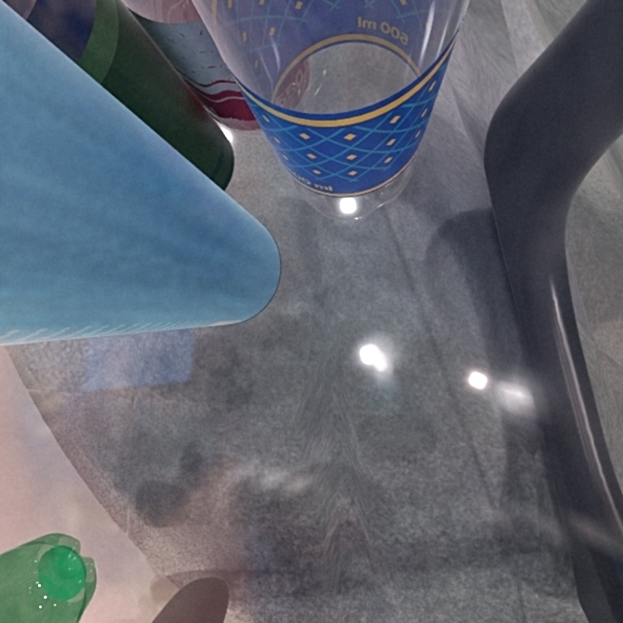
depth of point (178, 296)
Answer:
106 mm
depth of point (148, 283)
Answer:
88 mm
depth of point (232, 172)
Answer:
202 mm
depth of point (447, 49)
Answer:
81 mm
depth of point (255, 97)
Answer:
88 mm
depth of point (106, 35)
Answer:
103 mm
